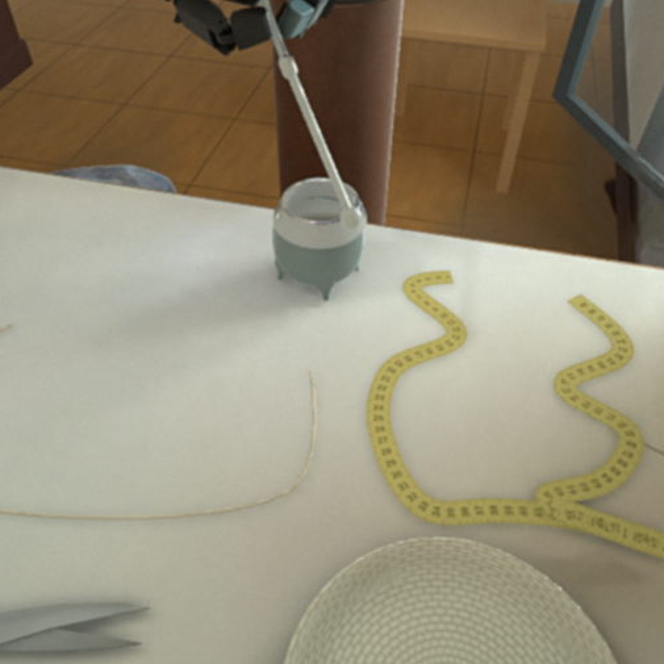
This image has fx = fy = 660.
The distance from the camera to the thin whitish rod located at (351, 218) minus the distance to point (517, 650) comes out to 6.9 centimetres.
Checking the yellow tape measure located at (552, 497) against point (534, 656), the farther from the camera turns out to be the yellow tape measure located at (552, 497).
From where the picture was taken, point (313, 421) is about 49.8 centimetres away.
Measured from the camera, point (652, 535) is 43.7 centimetres away.
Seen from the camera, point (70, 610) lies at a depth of 39.6 centimetres.
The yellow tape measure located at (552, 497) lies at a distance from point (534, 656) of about 10.7 centimetres.
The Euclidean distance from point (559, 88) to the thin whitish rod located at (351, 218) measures 105.7 centimetres.
